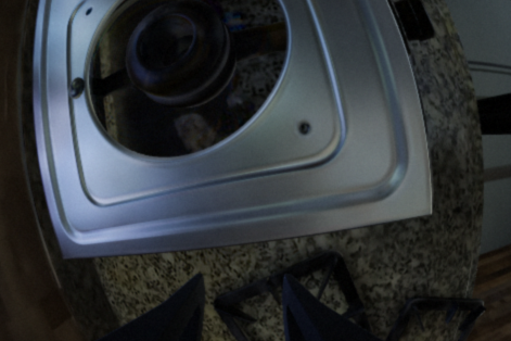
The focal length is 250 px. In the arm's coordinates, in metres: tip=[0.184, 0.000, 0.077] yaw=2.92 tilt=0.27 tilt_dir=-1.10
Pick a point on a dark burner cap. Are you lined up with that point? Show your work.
Dark burner cap: pixel (187, 77)
Going straight down, the gripper lands at: (271, 205)
Offset right in the picture ≈ -0.046 m
Offset up in the picture ≈ 0.110 m
Picture right, in the arm's axes = (cos(yaw), sin(yaw)) = (cos(2.92), sin(2.92)) = (-0.976, 0.220)
Picture up, in the arm's axes = (-sin(yaw), cos(yaw)) = (-0.220, -0.976)
Move = offset right × picture right + offset up × picture up = -0.046 × (-0.976, 0.220) + 0.110 × (-0.220, -0.976) = (0.021, -0.117) m
Goal = tip + move = (0.184, 0.000) + (0.021, -0.117) = (0.205, -0.117) m
Distance to move = √(0.021² + (-0.117)²) = 0.119 m
Lined up (within 0.02 m)? 0.119 ≥ 0.02, so no
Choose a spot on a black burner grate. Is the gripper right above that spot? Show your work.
Black burner grate: pixel (319, 260)
Going straight down, the gripper lands at: (271, 205)
Offset right in the picture ≈ 0.057 m
Offset up in the picture ≈ -0.058 m
Picture right, in the arm's axes = (cos(yaw), sin(yaw)) = (cos(2.92), sin(2.92)) = (-0.976, 0.220)
Picture up, in the arm's axes = (-sin(yaw), cos(yaw)) = (-0.220, -0.976)
Move = offset right × picture right + offset up × picture up = 0.057 × (-0.976, 0.220) + (-0.058) × (-0.220, -0.976) = (-0.043, 0.069) m
Goal = tip + move = (0.184, 0.000) + (-0.043, 0.069) = (0.141, 0.069) m
Distance to move = √((-0.043)² + 0.069²) = 0.081 m
Lined up (within 0.02 m)? 0.081 ≥ 0.02, so no
